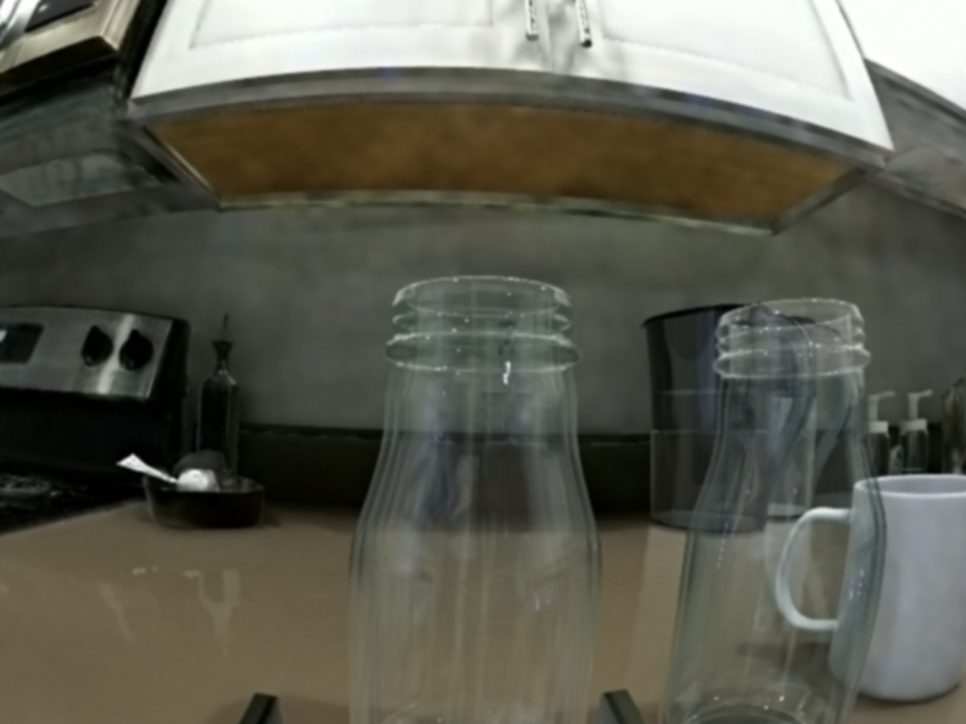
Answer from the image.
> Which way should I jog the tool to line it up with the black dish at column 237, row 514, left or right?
Pretty sure it's left.
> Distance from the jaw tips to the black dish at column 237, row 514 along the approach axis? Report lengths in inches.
It's 14.3 in.
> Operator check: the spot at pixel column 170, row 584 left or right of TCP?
My answer: left.
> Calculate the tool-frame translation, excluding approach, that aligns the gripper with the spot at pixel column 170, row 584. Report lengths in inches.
The sideways and vertical offset from the gripper's axis to the spot at pixel column 170, row 584 is 7.6 in to the left and 2.4 in down.
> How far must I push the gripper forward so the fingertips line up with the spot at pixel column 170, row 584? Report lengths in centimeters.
The spot at pixel column 170, row 584: 17.9 cm.
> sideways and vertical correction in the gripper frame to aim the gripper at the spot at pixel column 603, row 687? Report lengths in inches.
To line the gripper up with the spot at pixel column 603, row 687 in its own frame, it should move 3.1 in to the right and 2.3 in down.
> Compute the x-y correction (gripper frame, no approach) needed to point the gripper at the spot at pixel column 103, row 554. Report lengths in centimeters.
The in-plane displacement from the gripper axis to the spot at pixel column 103, row 554 amounts to 27.9 cm to the left and 6.2 cm down.
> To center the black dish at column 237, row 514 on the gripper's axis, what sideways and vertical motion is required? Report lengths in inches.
Move the gripper 8.3 in to the left and 2.4 in down.
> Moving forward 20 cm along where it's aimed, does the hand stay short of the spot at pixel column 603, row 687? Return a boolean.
False
